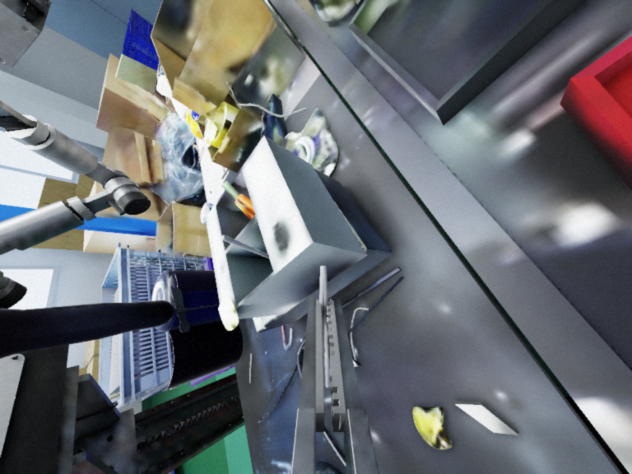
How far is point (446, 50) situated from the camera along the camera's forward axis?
253 mm

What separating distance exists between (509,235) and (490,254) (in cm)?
2.6

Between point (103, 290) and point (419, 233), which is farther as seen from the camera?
point (103, 290)

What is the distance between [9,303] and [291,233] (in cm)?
74.0

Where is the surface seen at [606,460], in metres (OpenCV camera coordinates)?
(0.215, 0.165, 0.154)

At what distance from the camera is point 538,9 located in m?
0.176

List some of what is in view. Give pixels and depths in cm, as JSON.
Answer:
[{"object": "black tool handle", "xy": [47, 333], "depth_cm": 21.2}]

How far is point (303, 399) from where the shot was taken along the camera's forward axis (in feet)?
0.233

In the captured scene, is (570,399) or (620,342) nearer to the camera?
(620,342)

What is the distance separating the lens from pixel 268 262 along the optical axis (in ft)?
0.878

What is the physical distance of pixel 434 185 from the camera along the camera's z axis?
241mm

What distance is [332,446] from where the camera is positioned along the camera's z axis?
28.6 centimetres

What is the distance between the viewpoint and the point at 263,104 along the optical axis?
0.479m

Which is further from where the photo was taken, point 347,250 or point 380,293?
point 380,293

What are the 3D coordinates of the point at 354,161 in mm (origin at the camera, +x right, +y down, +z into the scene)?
(60, -118, 326)

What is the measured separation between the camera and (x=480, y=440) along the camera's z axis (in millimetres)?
198

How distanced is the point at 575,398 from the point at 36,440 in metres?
0.583

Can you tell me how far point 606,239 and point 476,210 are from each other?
0.286ft
